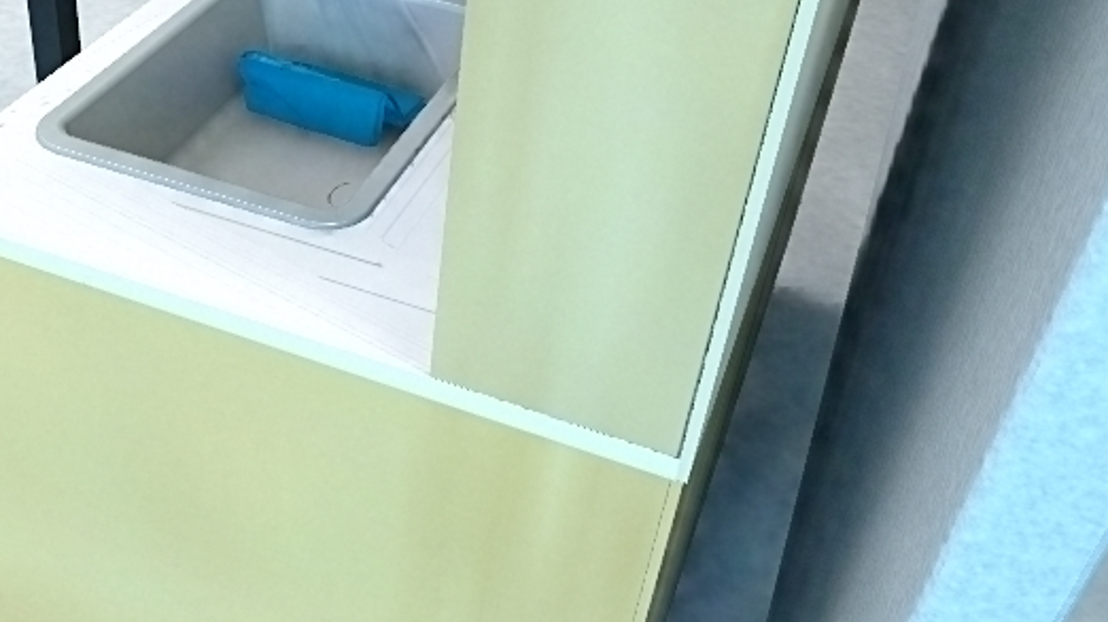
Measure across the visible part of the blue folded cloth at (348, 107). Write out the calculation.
Real size: about 10.7 cm
Edge pixels: (242, 76), (406, 125)
Size in the image = sqrt((406 - 242)^2 + (125 - 76)^2) = 171 px
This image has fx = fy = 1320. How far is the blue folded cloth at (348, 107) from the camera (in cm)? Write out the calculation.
Distance = focal length * real size / size in the image = 1320 * 10.7 / 171 = 82.6 cm
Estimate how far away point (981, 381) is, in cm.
41.4
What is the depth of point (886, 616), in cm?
46.3
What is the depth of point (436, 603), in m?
0.627
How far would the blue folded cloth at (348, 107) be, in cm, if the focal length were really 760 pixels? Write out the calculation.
Distance = focal length * real size / size in the image = 760 * 10.7 / 171 = 47.6 cm
